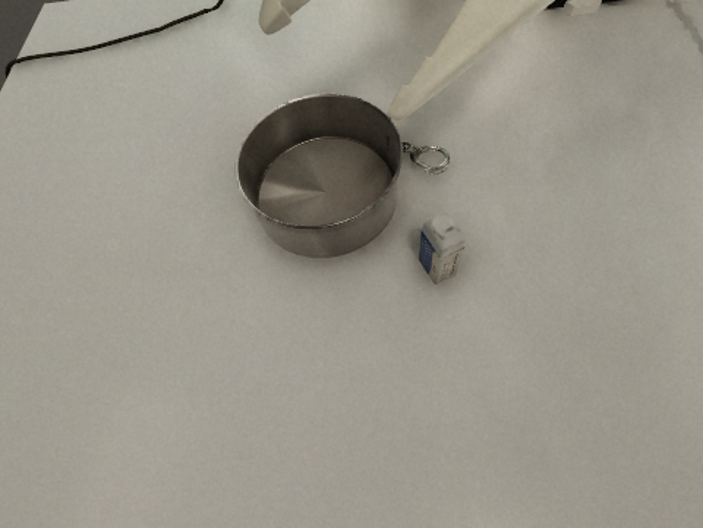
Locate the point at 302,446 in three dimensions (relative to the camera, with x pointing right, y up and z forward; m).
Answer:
(-0.021, -0.075, 0.167)

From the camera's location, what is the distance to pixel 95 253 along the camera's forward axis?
217 millimetres

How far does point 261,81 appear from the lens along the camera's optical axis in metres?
0.262

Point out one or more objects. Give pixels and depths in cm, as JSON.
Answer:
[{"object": "metal bowl", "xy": [295, 154], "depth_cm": 22.9}]

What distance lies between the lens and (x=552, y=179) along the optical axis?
211mm

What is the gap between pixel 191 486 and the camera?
0.538 ft

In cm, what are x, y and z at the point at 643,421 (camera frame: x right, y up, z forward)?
(11.2, -6.1, 16.1)

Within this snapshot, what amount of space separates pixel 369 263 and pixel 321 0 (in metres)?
0.213

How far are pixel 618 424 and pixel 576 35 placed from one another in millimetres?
223

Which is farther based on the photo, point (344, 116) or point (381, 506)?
point (344, 116)

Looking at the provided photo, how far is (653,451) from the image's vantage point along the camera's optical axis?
0.156 m

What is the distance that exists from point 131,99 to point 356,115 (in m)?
0.164

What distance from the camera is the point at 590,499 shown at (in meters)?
0.152

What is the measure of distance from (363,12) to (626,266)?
22.9 cm

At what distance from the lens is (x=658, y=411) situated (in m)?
0.162

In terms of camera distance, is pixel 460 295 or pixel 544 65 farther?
pixel 544 65

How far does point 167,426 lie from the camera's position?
0.175 meters

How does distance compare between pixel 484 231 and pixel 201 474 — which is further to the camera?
pixel 484 231
